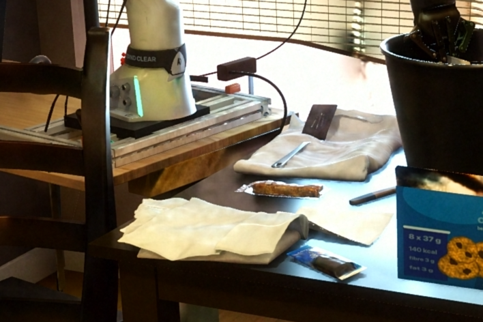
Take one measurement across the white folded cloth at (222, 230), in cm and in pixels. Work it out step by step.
True span ≈ 28.5 cm
Opposite edges: (127, 226), (307, 235)
Span in the image = √((307 - 127)² + (235 - 226)²) = 180 px
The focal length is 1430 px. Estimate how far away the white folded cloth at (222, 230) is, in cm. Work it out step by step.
Depth = focal length × true span / span in the image = 1430 × 28.5 / 180 = 226.4 cm
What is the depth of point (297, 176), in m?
2.594
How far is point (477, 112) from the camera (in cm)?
228.3
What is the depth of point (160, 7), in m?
2.784
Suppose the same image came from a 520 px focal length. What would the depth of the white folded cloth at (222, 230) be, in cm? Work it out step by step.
Depth = focal length × true span / span in the image = 520 × 28.5 / 180 = 82.3 cm
